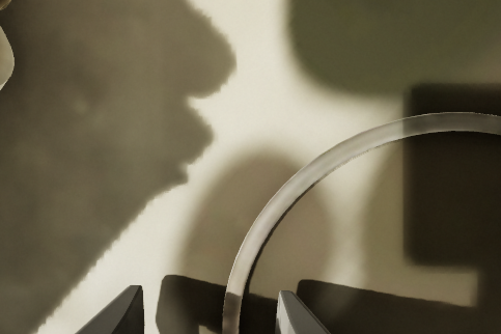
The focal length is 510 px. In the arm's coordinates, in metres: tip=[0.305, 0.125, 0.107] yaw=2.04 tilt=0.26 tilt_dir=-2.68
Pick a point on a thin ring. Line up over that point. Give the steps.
Thin ring: at (446, 123)
Spot straight below the gripper: (211, 290)
Error right in the image ≈ 0.050 m
Error up in the image ≈ 0.044 m
Image right, in the arm's axes = (cos(yaw), sin(yaw)) = (cos(2.04), sin(2.04)) = (-0.452, 0.892)
Image up, in the arm's axes = (-sin(yaw), cos(yaw)) = (-0.892, -0.452)
Move = error right × image right + error up × image up = 0.050 × (-0.452, 0.892) + 0.044 × (-0.892, -0.452) = (-0.062, 0.025) m
Goal = tip + move = (0.305, 0.125) + (-0.062, 0.025) = (0.243, 0.150) m
Length of the move = √((-0.062)² + 0.025²) = 0.067 m
Lined up to begin with (within 0.02 m)? 0.067 ≥ 0.02, so no
